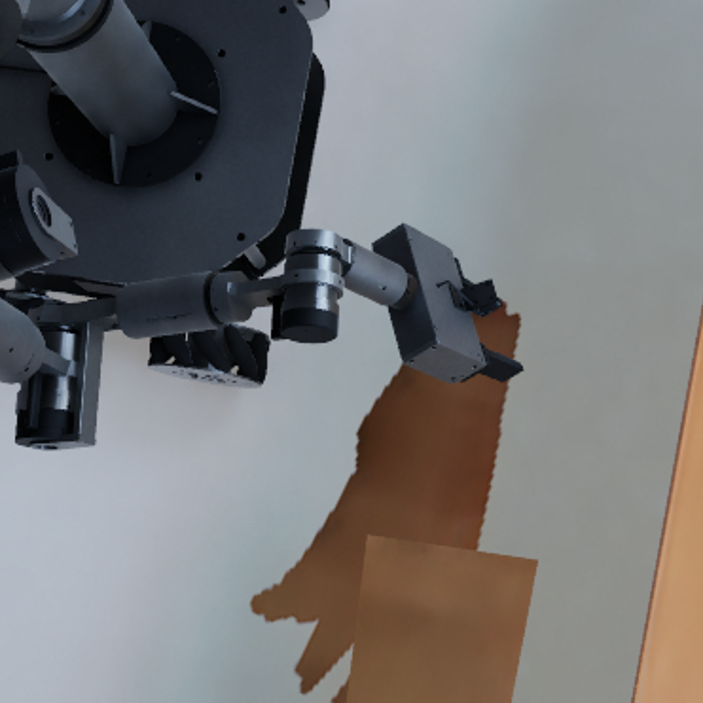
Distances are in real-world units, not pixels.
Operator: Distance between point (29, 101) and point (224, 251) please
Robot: about 0.37 m
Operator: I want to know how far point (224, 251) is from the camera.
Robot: about 1.87 m
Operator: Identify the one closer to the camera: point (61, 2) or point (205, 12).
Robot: point (61, 2)
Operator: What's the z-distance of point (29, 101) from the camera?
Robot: about 1.93 m
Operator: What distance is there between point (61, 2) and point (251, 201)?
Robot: about 0.47 m
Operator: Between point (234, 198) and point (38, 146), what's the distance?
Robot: about 0.30 m
